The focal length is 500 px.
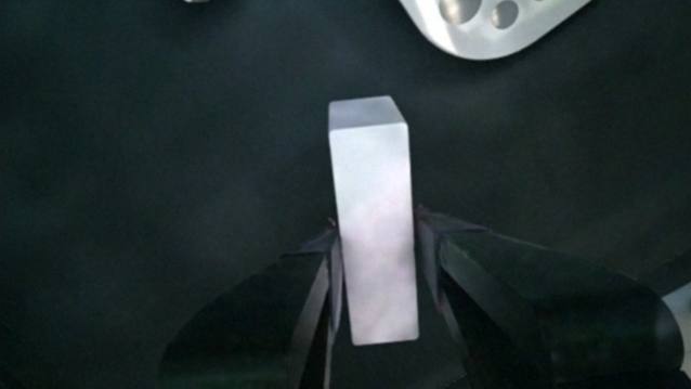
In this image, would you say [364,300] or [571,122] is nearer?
[364,300]

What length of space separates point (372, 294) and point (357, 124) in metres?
0.050

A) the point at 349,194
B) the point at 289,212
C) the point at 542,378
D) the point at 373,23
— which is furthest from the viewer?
the point at 289,212

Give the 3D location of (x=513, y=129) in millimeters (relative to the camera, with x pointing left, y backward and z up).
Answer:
(-70, -205, 27)

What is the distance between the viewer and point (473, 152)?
208 mm

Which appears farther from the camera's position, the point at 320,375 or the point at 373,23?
the point at 373,23

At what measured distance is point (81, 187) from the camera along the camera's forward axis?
8.09 inches

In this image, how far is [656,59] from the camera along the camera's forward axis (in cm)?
19.7

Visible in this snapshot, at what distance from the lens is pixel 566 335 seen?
0.072 meters

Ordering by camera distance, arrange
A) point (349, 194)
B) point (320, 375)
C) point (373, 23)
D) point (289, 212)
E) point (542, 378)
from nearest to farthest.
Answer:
point (542, 378) → point (320, 375) → point (349, 194) → point (373, 23) → point (289, 212)

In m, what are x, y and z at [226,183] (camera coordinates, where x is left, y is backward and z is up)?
(0.050, -0.208, 0.005)

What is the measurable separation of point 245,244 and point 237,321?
138 mm

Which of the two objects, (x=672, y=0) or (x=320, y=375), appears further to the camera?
(x=672, y=0)

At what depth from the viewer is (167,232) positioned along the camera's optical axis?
8.46 inches

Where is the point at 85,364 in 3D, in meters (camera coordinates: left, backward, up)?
(0.125, -0.238, -0.082)

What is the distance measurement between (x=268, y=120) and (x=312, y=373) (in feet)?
0.372

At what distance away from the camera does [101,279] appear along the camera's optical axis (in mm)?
222

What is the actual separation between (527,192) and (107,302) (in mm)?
195

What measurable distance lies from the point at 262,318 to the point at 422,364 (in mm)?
183

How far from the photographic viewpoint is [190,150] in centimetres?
20.2

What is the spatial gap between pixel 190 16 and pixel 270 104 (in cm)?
4.3

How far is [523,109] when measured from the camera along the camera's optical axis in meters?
0.202

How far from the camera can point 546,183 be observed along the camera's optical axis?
215 millimetres
